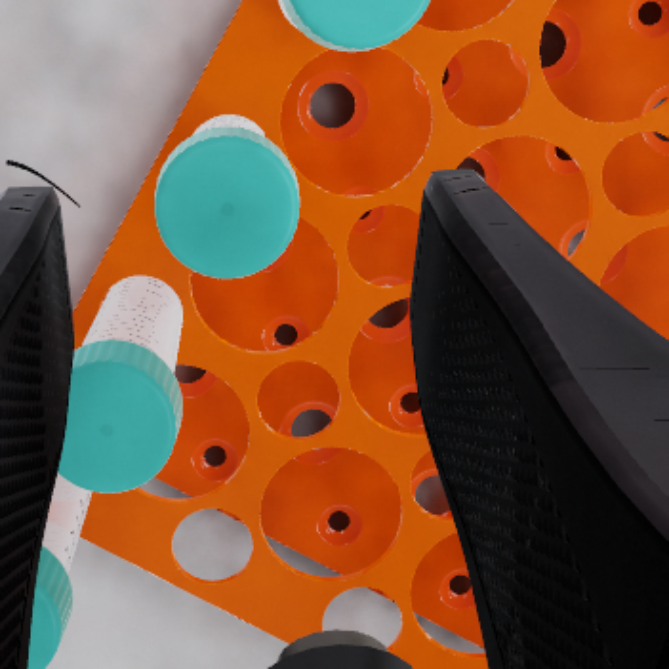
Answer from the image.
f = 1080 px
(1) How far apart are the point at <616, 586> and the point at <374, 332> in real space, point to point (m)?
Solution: 0.202
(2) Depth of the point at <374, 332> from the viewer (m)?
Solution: 0.271
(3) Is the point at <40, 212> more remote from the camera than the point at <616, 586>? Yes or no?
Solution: Yes.
